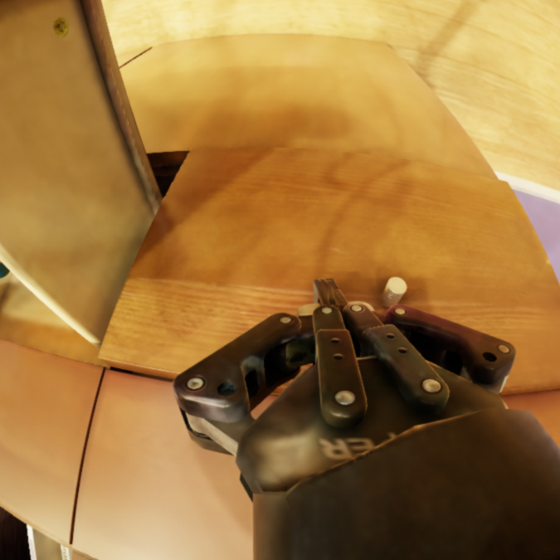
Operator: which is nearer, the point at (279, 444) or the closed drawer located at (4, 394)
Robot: The point at (279, 444), by the look of it.
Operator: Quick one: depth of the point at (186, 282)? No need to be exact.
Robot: Roughly 19 centimetres.
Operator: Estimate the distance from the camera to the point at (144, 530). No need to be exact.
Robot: That's 11 centimetres.
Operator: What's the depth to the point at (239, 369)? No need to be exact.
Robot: The point at (239, 369) sits about 9 centimetres away.
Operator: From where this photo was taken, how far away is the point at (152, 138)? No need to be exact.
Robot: Roughly 31 centimetres from the viewpoint.
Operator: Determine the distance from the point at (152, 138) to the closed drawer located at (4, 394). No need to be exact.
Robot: Around 31 centimetres, point to point.
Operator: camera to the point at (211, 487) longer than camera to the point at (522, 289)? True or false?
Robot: False.
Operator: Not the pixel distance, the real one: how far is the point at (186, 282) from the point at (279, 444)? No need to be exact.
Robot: About 14 centimetres, straight-line.
